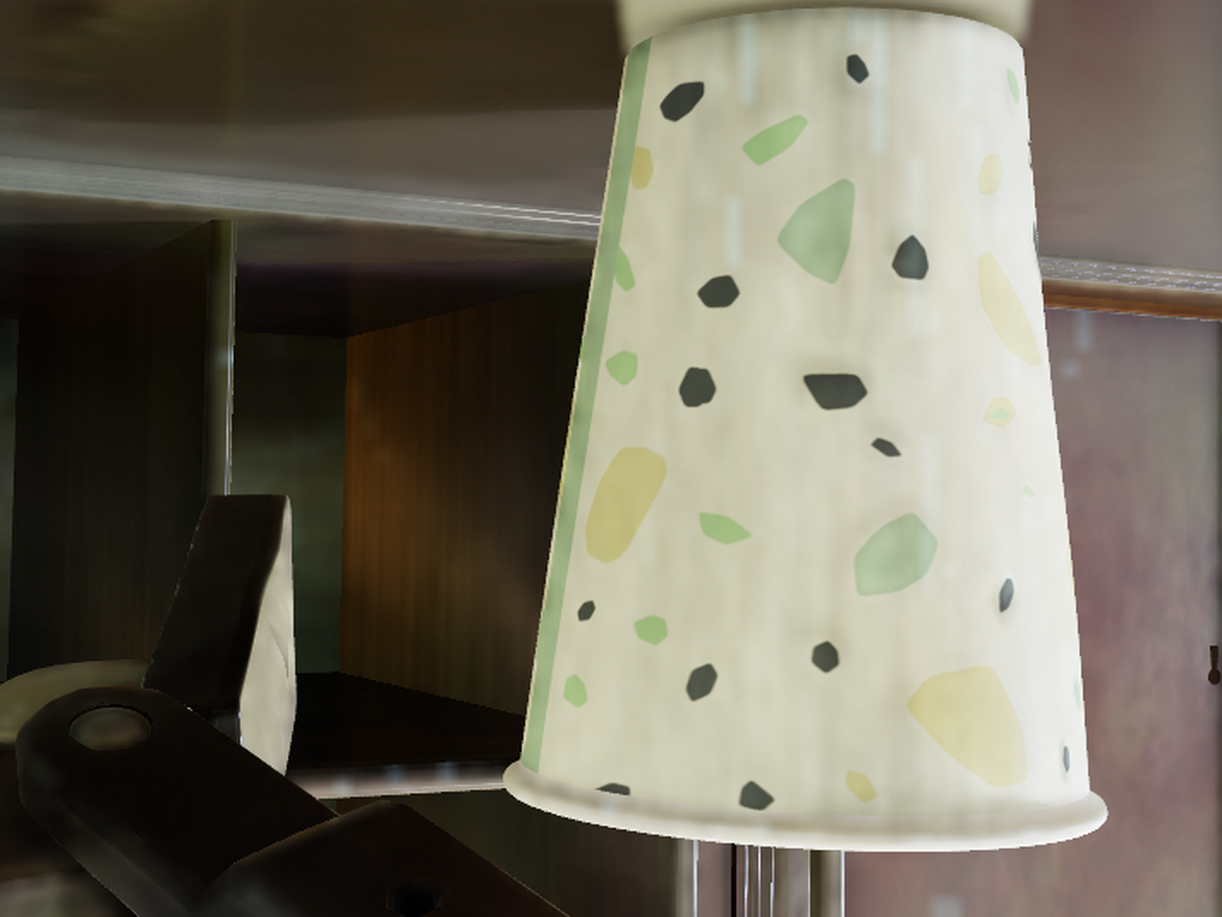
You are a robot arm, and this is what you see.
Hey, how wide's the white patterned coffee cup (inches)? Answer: 2.7
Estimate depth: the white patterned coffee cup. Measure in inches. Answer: 9.5
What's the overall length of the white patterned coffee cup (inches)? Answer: 4.4
